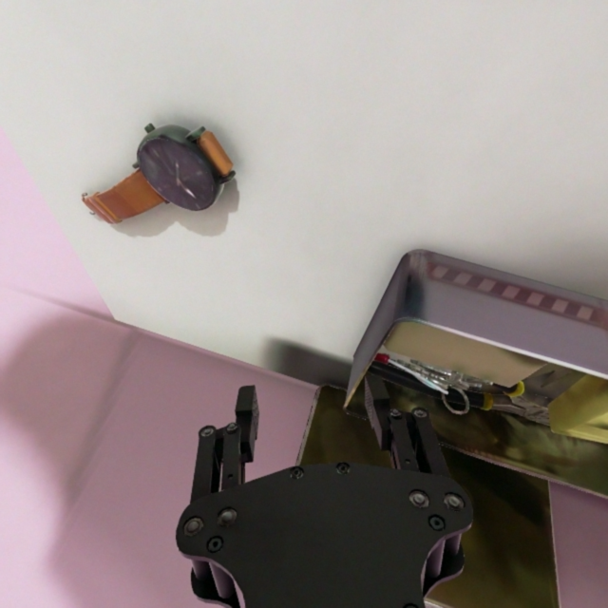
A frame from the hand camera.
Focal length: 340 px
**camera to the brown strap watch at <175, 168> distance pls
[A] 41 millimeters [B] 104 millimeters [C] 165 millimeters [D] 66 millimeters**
[C]

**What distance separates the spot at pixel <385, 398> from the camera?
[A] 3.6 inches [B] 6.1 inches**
[B]

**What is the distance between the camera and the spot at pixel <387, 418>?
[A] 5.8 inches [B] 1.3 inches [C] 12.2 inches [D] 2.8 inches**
[A]

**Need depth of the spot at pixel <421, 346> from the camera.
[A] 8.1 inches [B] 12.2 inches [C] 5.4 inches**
[A]

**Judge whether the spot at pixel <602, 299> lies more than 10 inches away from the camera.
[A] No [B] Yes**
[A]

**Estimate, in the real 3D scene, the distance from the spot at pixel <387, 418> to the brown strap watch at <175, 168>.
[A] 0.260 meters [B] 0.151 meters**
[B]

